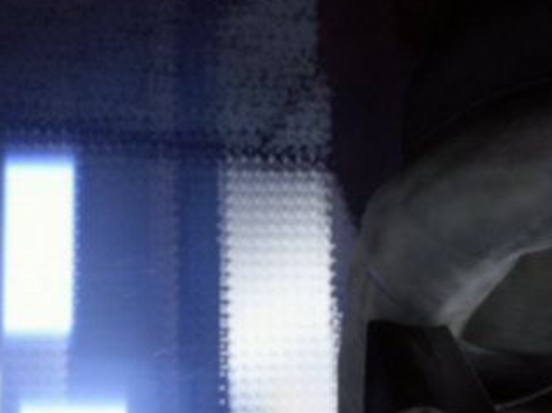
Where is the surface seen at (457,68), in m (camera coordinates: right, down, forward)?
(0.024, -0.018, 0.157)

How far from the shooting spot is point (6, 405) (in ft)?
1.31

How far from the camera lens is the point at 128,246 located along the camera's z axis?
24.8 cm

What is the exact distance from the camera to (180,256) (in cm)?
25.6

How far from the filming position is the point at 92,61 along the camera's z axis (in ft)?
0.56

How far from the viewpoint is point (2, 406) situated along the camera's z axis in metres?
0.40

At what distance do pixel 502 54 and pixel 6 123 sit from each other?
0.08 metres

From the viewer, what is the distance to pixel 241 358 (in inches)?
13.66

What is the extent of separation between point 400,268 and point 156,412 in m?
0.28

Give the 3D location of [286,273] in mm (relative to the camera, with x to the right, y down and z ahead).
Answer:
(2, 15, 271)

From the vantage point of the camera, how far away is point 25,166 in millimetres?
206

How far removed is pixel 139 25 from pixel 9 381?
228mm

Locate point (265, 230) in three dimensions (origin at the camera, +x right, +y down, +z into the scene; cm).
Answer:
(-0.2, 0.5, 24.2)

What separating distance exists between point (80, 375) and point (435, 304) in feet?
0.73

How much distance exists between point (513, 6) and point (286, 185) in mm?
79

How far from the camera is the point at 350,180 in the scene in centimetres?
21.8

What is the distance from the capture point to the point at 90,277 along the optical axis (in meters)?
0.27
